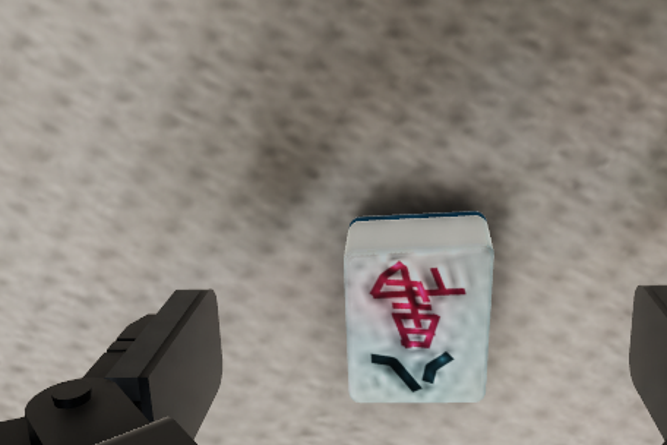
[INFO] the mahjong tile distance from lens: 16.2 centimetres.
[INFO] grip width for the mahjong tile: 3.3 centimetres.
